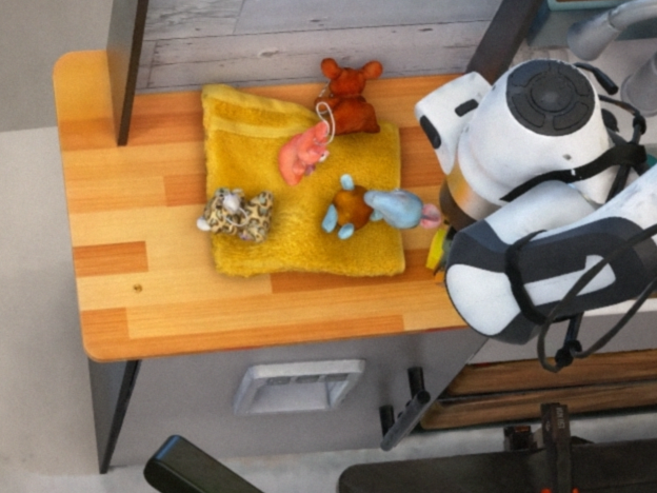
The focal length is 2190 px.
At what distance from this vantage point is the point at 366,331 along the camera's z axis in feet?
6.542

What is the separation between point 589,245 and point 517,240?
0.096m

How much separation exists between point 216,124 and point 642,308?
1.431ft

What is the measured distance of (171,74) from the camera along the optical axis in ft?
6.558

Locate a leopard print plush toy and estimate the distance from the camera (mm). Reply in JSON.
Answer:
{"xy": [216, 215], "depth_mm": 1960}

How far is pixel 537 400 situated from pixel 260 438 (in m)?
0.313

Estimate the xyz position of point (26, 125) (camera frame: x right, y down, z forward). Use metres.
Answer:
(-0.362, -0.144, 2.623)

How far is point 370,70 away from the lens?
2.026m

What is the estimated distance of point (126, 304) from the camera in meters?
1.967

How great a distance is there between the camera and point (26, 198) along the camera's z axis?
259.4 cm

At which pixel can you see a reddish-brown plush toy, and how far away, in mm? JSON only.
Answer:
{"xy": [347, 81], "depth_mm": 2022}

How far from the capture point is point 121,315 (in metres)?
1.963

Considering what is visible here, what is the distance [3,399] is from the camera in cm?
251.3

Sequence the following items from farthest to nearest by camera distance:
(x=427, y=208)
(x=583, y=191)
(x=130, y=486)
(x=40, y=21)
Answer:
1. (x=40, y=21)
2. (x=130, y=486)
3. (x=427, y=208)
4. (x=583, y=191)

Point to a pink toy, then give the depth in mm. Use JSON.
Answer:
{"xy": [294, 161], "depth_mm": 1985}

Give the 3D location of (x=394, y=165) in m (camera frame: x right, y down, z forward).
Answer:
(0.061, -0.075, 2.035)

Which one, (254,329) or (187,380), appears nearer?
(254,329)

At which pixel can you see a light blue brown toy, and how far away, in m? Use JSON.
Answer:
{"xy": [389, 204], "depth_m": 1.961}

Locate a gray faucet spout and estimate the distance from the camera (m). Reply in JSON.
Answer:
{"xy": [586, 42], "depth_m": 1.951}

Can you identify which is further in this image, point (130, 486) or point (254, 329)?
point (130, 486)

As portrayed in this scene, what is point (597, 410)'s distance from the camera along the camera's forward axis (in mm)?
2544

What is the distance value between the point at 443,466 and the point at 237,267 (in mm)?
295
